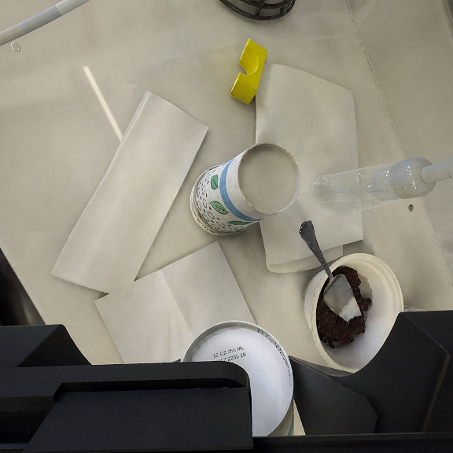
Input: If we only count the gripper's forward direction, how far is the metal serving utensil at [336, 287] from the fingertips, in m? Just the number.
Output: 0.161
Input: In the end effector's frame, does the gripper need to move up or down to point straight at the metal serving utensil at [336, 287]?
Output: down
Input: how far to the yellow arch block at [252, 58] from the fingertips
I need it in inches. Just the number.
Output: 13.7
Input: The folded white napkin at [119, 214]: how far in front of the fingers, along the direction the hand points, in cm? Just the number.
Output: 13.8
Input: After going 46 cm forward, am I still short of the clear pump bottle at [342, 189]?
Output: no
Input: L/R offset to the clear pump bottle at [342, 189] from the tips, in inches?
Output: right: 5.8
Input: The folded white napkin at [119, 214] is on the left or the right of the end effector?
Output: left
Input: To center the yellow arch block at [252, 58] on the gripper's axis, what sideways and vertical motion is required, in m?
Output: right: 0.029, up: 0.241
